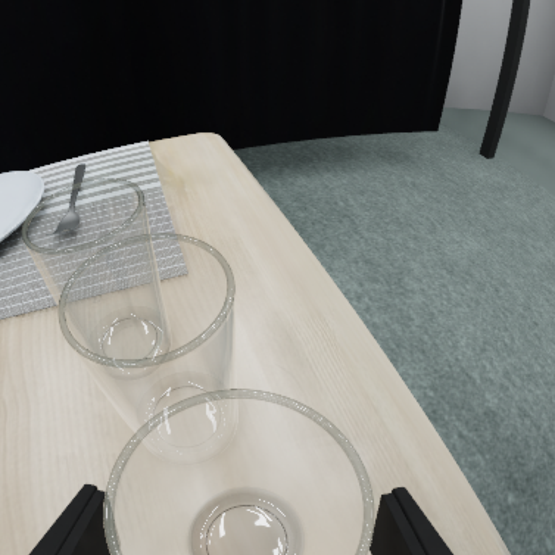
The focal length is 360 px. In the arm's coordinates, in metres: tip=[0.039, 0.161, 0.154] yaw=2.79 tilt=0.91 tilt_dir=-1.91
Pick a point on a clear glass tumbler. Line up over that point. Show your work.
Clear glass tumbler: at (152, 312)
Going straight down, the gripper lands at: (248, 549)
Gap right in the image ≈ -0.047 m
Gap up in the image ≈ 0.098 m
Image right, in the arm's axes = (cos(yaw), sin(yaw)) = (cos(2.79), sin(2.79)) = (-0.939, 0.344)
Image up, in the arm's axes = (-sin(yaw), cos(yaw)) = (-0.344, -0.939)
Move = gap right × image right + gap up × image up = -0.047 × (-0.939, 0.344) + 0.098 × (-0.344, -0.939) = (0.010, -0.108) m
New position = tip + move = (0.039, 0.161) + (0.010, -0.108) = (0.049, 0.053) m
Length of the move = √(0.010² + (-0.108)²) = 0.108 m
Lined up before moving (within 0.02 m)? 0.108 ≥ 0.02, so no
